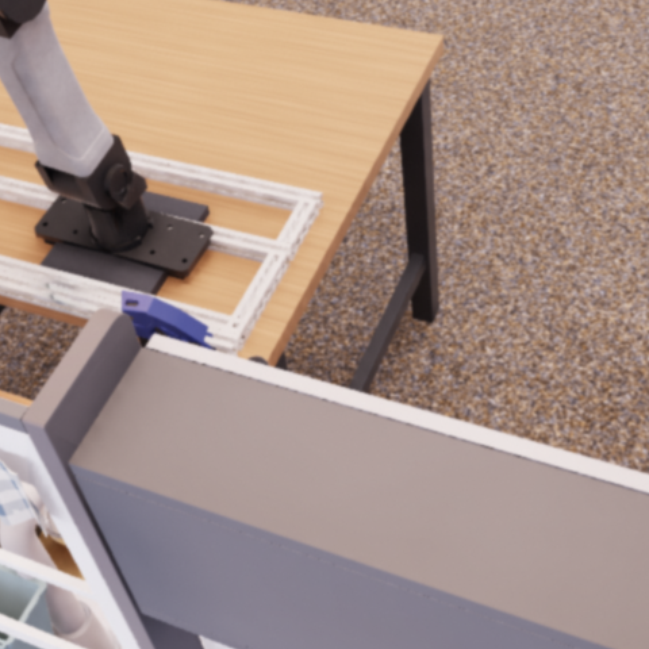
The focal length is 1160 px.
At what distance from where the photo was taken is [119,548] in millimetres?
566

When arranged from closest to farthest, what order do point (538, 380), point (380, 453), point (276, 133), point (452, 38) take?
point (380, 453)
point (276, 133)
point (538, 380)
point (452, 38)

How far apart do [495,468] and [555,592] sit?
5.9 cm

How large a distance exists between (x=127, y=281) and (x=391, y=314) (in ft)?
1.75

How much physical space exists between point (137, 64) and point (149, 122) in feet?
0.40

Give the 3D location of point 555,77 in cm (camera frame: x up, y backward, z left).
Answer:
(46.8, -220.5, -43.7)

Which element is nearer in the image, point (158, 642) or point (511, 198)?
point (158, 642)

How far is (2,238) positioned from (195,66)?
352 mm

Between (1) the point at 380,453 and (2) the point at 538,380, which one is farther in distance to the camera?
(2) the point at 538,380

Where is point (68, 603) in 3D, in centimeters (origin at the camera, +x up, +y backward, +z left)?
(-21.5, -89.1, 19.7)

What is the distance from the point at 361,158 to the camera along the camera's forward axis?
1342mm

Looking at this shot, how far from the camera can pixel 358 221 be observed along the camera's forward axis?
2018mm

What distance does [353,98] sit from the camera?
1.41m

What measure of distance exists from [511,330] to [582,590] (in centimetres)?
139.7

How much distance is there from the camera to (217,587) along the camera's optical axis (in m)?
0.55

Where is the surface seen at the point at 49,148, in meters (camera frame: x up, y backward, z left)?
(0.171, -1.114, 0.267)

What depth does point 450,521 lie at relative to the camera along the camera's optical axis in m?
0.48

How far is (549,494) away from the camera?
0.48m

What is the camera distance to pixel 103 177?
115.5cm

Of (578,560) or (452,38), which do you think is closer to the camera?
(578,560)

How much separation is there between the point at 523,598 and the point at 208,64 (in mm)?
1146

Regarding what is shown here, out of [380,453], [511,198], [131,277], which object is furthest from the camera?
[511,198]

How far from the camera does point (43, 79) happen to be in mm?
1039
